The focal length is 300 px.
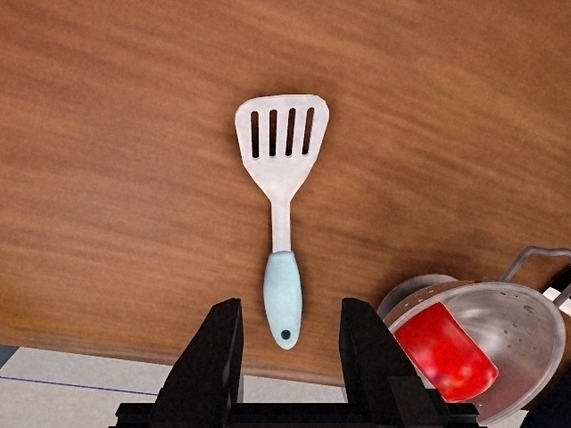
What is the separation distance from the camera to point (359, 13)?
0.115 m

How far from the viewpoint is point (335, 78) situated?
0.402 ft

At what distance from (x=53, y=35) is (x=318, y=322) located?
172 mm

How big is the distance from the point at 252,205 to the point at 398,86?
0.264 feet

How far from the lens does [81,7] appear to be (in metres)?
0.105

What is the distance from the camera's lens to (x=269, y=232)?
0.146 meters

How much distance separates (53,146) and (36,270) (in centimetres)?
6.1

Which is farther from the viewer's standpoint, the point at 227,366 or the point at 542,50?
the point at 542,50

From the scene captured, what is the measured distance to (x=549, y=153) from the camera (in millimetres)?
146

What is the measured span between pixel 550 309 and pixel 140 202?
0.185 metres

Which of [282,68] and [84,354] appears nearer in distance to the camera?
[282,68]

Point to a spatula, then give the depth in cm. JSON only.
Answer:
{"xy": [287, 297], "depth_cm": 14.7}

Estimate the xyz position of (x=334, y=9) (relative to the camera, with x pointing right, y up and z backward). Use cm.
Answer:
(1.8, 7.6, -11.3)

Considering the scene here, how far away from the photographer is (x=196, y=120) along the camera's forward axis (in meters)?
0.123

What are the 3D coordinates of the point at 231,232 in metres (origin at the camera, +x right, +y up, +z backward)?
(-0.026, -0.009, -0.144)

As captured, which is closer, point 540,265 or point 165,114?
point 165,114

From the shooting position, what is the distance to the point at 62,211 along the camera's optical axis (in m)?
0.132

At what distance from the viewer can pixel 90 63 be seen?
112mm
